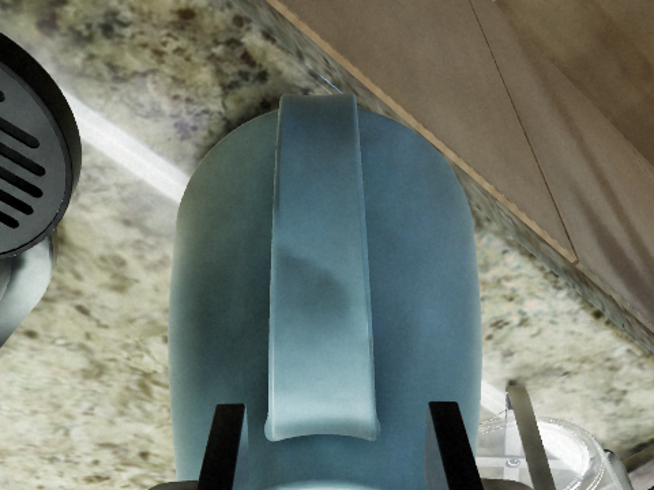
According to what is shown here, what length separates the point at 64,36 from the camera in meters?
0.29

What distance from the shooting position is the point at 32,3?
0.28 m

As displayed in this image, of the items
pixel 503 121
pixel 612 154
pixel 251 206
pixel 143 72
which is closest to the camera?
pixel 251 206

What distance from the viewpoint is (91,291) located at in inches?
14.78

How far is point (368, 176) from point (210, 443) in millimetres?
137

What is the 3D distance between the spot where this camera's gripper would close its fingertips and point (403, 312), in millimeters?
64

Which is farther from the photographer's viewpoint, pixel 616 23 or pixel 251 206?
pixel 616 23

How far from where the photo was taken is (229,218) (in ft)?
0.89

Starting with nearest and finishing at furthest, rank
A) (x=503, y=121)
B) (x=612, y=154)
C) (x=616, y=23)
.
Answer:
1. (x=503, y=121)
2. (x=612, y=154)
3. (x=616, y=23)

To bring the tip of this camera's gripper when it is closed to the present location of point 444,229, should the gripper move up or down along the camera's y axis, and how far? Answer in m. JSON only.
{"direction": "up", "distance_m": 0.051}

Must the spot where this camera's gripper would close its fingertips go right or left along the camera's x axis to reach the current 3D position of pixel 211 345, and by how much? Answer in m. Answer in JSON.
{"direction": "left", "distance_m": 0.039}

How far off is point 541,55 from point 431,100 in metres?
0.63

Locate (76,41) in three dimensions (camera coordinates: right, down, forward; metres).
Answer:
(-0.097, -0.079, 0.293)

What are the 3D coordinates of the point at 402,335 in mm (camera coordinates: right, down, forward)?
(23, 28, 234)

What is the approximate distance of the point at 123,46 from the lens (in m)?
0.29

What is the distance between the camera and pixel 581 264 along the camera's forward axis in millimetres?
523

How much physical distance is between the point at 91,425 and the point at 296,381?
0.932 ft

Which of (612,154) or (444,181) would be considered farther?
(612,154)

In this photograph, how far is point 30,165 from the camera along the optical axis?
25.7 cm

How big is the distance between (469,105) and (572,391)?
0.778 ft

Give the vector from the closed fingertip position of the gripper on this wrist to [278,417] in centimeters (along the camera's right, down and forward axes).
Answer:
(-1.5, 0.1, 1.9)

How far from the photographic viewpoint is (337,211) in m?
0.20

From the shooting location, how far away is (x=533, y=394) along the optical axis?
16.84 inches

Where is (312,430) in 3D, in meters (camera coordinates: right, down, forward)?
(-0.004, 0.051, 0.208)

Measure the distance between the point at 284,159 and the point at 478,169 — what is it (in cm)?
29.9

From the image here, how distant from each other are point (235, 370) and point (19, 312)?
182mm

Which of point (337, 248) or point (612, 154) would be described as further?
point (612, 154)
